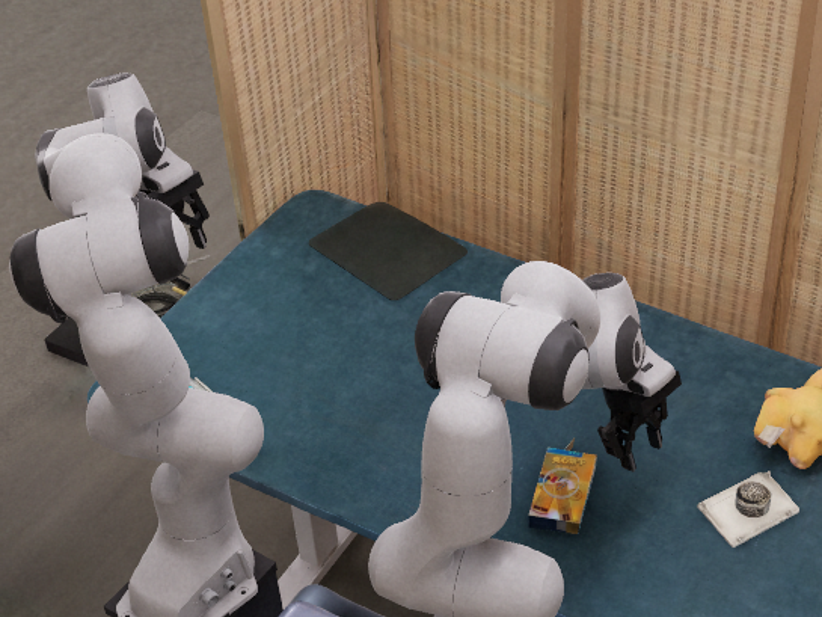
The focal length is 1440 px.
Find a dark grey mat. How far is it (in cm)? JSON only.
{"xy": [356, 242], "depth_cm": 289.3}
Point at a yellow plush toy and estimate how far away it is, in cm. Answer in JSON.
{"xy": [792, 427], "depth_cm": 243.1}
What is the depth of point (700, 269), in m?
3.034
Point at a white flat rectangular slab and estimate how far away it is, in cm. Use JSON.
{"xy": [732, 530], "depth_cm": 236.2}
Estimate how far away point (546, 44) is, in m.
2.870
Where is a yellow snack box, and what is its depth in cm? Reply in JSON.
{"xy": [546, 515], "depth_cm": 234.9}
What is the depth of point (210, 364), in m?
2.631
